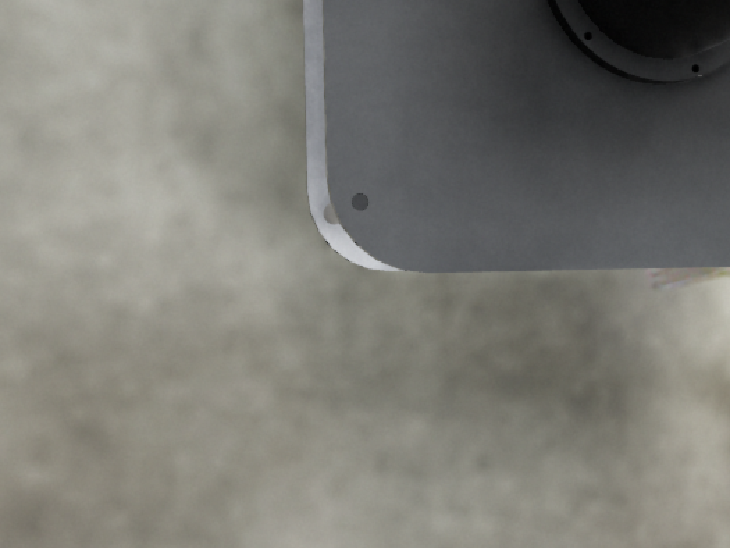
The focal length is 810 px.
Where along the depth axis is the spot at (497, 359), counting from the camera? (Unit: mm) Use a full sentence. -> The distance from the camera to the spot at (497, 359) is 1037 millimeters.
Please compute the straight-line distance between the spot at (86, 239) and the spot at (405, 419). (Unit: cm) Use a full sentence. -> Between the spot at (86, 239) and the spot at (405, 419), the distance is 43.6 centimeters.
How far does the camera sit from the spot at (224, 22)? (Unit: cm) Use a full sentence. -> The depth of the spot at (224, 22) is 97.4 centimeters.
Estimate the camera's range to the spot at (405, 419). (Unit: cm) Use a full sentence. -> The spot at (405, 419) appears at a camera distance of 101.7 centimeters.
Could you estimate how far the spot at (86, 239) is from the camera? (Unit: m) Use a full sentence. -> The spot at (86, 239) sits 0.952 meters from the camera.
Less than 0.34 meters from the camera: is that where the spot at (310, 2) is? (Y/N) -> N
